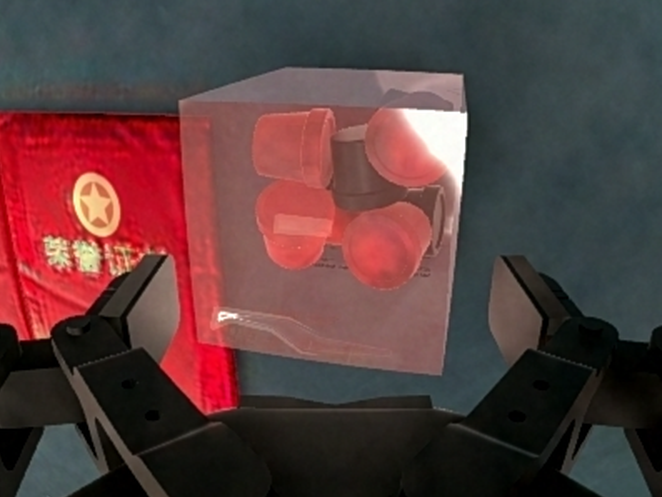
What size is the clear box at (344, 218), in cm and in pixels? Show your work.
Physical span ≈ 8.2 cm
Opposite edges: (185, 209), (458, 225)
Span in the image = √((458 - 185)² + (225 - 209)²) = 273 px
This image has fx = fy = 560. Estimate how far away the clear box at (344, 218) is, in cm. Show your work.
Distance from the camera = focal length × physical span / span in the image = 560 × 8.2 / 273 = 16.8 cm
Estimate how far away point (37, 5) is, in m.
0.279
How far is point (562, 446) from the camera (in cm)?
8.1
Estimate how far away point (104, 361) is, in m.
0.082
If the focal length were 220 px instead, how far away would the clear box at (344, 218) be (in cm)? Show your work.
Distance from the camera = focal length × physical span / span in the image = 220 × 8.2 / 273 = 6.6 cm
